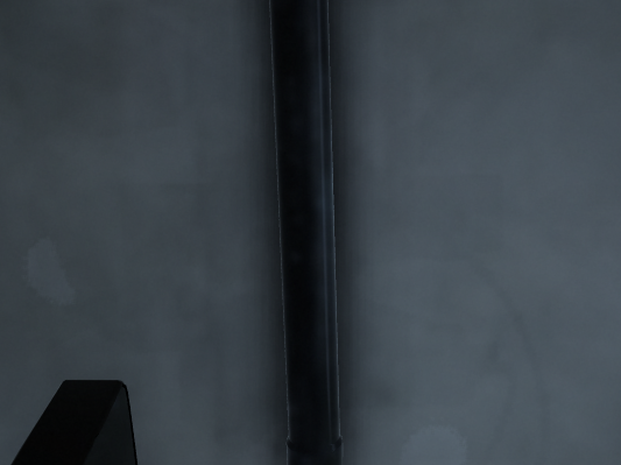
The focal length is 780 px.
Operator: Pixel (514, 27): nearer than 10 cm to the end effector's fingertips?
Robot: yes
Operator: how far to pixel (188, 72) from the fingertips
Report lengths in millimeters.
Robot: The gap is 75 mm.
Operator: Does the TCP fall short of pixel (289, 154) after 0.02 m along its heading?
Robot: yes
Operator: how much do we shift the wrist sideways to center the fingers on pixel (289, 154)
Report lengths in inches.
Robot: It's 0.6 in to the left.
